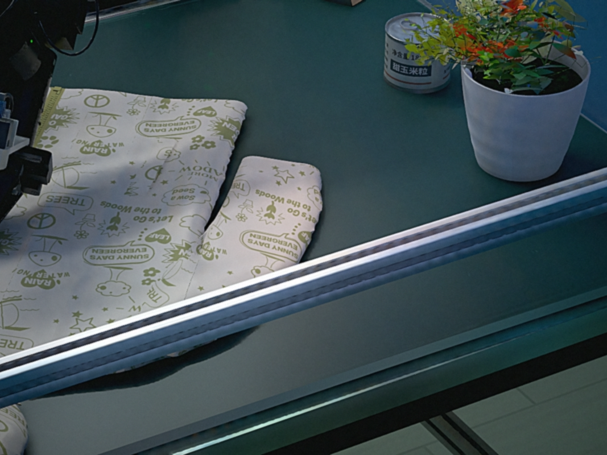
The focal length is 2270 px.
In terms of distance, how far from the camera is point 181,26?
2615 millimetres

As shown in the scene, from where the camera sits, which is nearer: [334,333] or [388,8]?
[334,333]

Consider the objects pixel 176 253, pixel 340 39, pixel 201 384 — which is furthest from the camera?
pixel 340 39

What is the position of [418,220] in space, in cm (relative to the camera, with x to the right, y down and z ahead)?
(11.5, -0.7, 226.5)

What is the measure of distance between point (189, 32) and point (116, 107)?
0.22 meters

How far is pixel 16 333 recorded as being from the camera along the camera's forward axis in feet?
6.76

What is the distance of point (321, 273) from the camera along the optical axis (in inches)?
79.23

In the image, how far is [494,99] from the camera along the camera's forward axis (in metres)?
2.27

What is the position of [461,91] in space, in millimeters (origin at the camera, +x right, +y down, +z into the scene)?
(173, -150, 2493)

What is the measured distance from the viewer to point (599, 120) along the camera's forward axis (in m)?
2.53

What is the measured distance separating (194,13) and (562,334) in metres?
0.71

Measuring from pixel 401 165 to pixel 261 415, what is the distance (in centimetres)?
43.6

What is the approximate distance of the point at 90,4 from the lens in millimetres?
2634

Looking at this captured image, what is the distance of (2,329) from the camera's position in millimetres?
2065

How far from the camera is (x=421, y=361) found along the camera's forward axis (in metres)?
2.09

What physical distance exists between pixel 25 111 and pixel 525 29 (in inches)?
19.90

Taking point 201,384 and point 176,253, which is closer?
point 201,384
